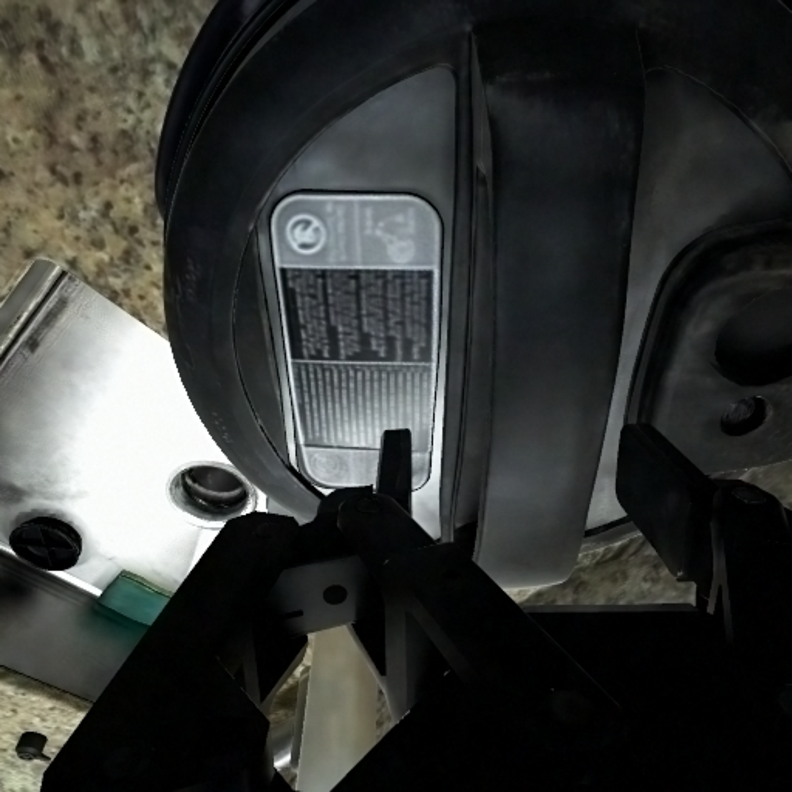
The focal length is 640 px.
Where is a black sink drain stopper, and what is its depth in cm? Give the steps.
Position in the image: (54, 540)
Opposite edges: (9, 543), (81, 543)
Span in the image = 81 - 9 = 72 px
Actual span ≈ 8.4 cm
Depth = focal length * actual span / span in the image = 640 * 8.4 / 72 = 74.7 cm
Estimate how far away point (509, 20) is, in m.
0.145
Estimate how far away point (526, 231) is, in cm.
13.4
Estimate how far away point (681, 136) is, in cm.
16.2
